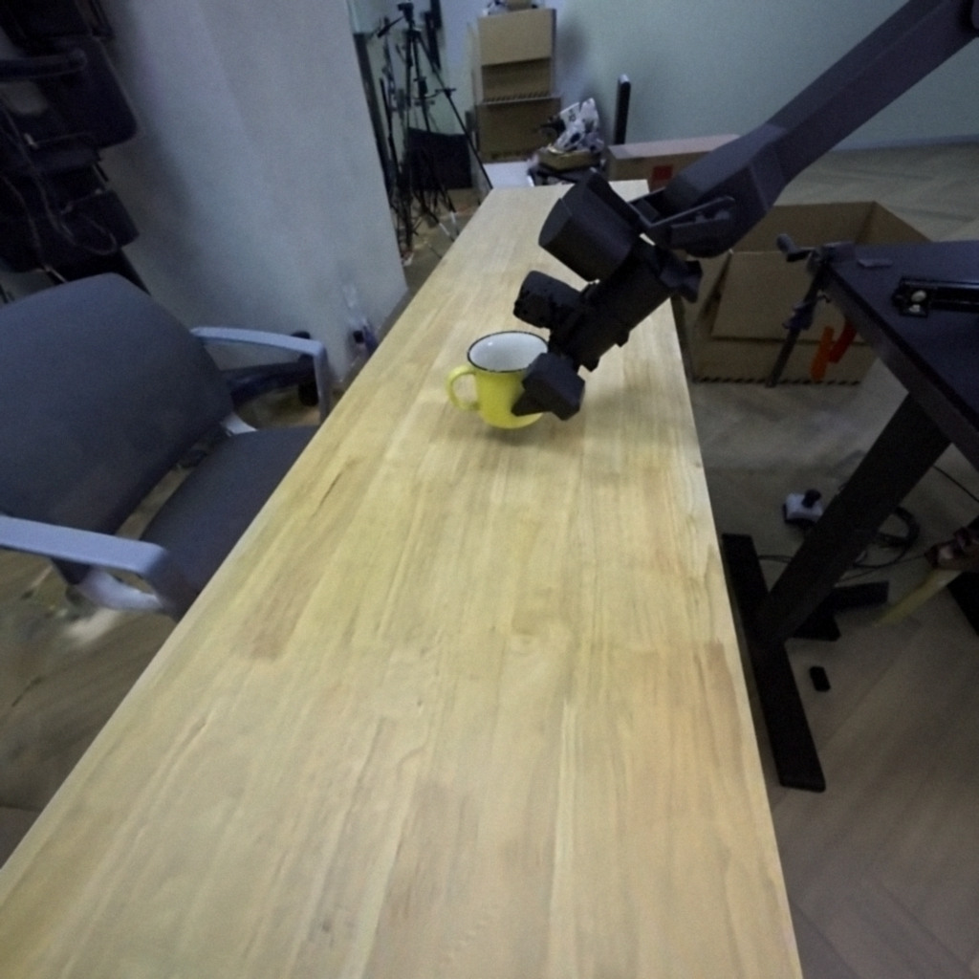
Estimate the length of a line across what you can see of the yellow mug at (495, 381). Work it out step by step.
True span ≈ 11.5 cm
Edge pixels: (491, 424), (501, 331)
Apparent span = √((501 − 491)² + (424 − 331)²) = 94 px
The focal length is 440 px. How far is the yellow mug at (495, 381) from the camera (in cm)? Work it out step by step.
Depth = focal length × true span ÷ apparent span = 440 × 11.5 ÷ 94 = 53.8 cm
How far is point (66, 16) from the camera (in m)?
1.05
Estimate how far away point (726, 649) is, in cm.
36.4
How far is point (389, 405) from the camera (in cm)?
65.5
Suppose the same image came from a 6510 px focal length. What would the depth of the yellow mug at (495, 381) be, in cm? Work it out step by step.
Depth = focal length × true span ÷ apparent span = 6510 × 11.5 ÷ 94 = 796.4 cm
